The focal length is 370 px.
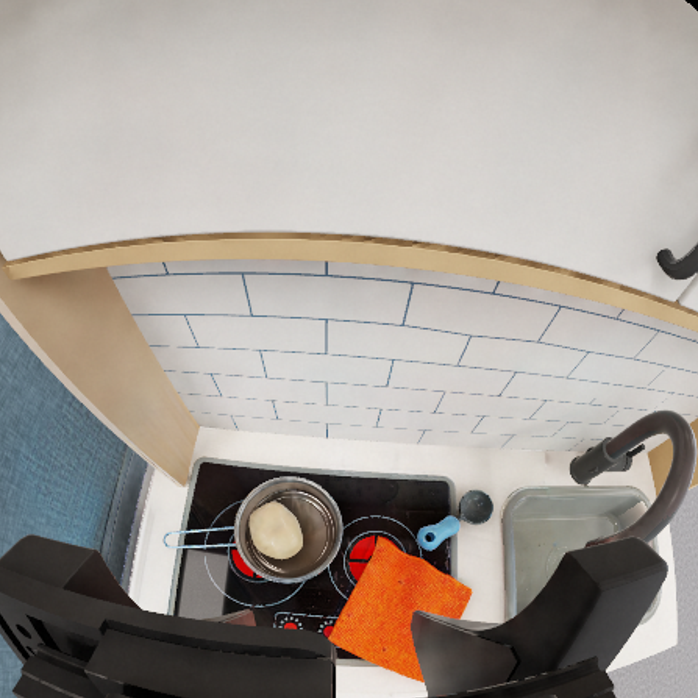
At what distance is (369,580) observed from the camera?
0.932ft

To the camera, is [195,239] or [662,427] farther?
[662,427]

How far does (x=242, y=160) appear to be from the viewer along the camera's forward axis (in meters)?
0.092

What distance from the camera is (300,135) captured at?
8.6cm

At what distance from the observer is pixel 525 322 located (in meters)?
0.224

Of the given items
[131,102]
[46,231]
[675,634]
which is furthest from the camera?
[675,634]

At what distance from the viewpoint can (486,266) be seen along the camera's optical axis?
11.7cm

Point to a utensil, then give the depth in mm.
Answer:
[481, 503], 337 mm

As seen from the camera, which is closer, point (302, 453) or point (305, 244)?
point (305, 244)

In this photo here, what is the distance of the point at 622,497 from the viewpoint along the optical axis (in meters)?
0.345

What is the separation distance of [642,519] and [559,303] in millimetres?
177

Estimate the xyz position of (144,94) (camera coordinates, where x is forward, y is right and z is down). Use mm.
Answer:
(72, -53, -72)

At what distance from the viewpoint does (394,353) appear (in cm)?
26.1

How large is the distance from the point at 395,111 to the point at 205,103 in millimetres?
49

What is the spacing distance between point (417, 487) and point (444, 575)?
0.309ft

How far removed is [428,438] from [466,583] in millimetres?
157

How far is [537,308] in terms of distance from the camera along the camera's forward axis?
0.213 meters

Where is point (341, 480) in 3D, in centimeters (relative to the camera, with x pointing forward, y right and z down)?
(35.0, -0.8, 13.1)

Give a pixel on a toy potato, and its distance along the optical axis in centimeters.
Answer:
[278,530], 28.0 centimeters
